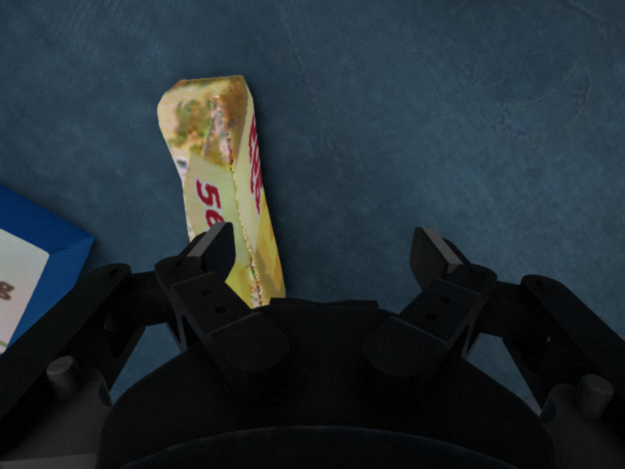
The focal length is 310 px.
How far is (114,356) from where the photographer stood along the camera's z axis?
0.091m

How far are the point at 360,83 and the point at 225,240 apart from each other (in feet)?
0.544

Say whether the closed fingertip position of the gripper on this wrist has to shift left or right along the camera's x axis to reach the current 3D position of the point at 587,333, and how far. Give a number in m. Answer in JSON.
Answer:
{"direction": "right", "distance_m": 0.062}

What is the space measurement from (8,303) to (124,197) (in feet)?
0.357

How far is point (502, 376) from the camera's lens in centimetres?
28.7

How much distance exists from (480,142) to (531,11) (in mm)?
91

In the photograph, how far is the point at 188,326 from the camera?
8.5cm

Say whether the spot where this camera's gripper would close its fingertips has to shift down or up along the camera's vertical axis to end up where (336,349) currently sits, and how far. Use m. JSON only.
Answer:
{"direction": "down", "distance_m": 0.025}

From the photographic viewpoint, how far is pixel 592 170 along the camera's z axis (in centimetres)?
24.0

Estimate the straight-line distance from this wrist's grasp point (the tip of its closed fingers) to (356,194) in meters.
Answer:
0.106

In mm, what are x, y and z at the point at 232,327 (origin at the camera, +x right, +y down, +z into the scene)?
(-17, 19, 64)

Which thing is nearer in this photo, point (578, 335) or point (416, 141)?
point (578, 335)

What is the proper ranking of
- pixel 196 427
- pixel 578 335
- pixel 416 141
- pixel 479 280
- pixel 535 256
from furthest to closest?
1. pixel 535 256
2. pixel 416 141
3. pixel 479 280
4. pixel 578 335
5. pixel 196 427

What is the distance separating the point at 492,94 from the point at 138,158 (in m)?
0.277

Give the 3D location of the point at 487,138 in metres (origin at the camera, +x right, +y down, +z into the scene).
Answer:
(0.135, -0.074, 0.236)

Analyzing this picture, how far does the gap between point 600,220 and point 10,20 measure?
1.566ft

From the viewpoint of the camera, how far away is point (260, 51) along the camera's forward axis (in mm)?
225

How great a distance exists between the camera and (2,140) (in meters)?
0.245

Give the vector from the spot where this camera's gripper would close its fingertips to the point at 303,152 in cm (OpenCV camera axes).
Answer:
(-1.2, -6.6, 8.9)

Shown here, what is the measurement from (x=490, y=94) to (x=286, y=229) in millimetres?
185

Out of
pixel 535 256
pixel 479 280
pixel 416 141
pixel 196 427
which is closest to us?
pixel 196 427

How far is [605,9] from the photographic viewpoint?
0.702ft

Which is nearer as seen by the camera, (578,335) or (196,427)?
(196,427)

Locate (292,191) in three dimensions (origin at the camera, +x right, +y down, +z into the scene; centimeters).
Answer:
(-1.6, -3.5, 25.0)

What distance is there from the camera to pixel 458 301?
0.256 feet

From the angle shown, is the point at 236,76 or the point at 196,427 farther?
the point at 236,76

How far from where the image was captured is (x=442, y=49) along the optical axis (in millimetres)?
222
